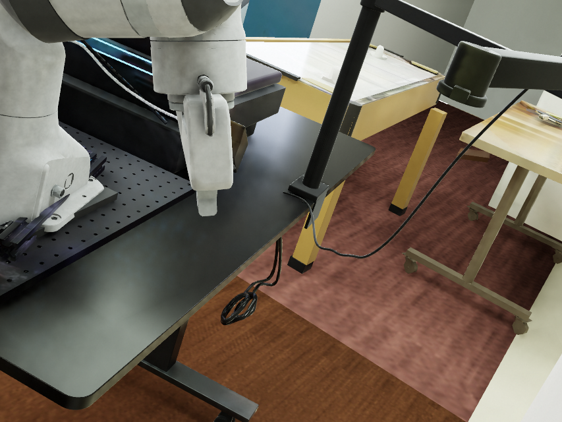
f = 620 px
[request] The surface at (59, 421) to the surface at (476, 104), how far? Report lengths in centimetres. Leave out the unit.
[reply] 145.6
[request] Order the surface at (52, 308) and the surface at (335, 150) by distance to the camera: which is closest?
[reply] surface at (52, 308)
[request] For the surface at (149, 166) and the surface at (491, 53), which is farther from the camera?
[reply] surface at (149, 166)
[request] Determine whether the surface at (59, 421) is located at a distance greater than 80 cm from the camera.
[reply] Yes.
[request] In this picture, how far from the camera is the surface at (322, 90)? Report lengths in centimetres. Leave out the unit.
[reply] 218.8
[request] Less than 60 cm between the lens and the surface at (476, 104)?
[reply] Yes.
